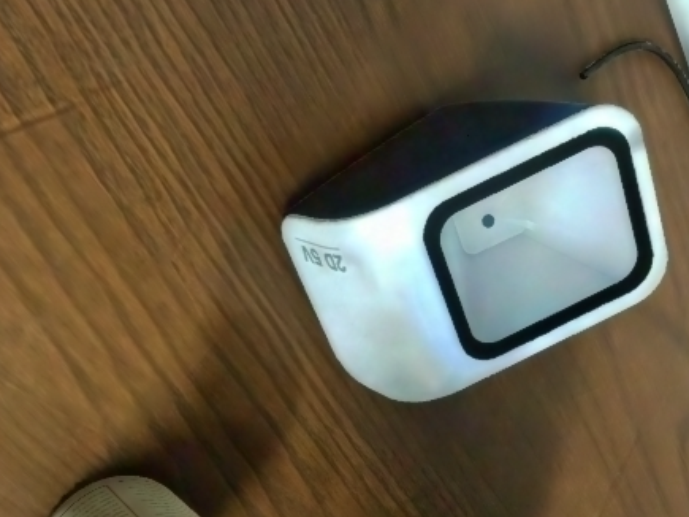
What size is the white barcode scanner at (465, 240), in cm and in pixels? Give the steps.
Real size ≈ 14.0 cm
Endpoints: (317, 313), (645, 152)
Size in the image = √((645 - 317)² + (313 - 152)²) = 365 px
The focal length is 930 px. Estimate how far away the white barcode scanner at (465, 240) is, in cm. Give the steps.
Depth = focal length × real size / size in the image = 930 × 14.0 / 365 = 35.7 cm
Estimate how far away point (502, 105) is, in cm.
36.8
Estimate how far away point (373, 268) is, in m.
0.347
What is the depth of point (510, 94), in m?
0.431
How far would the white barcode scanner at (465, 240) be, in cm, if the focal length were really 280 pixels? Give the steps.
Depth = focal length × real size / size in the image = 280 × 14.0 / 365 = 10.7 cm
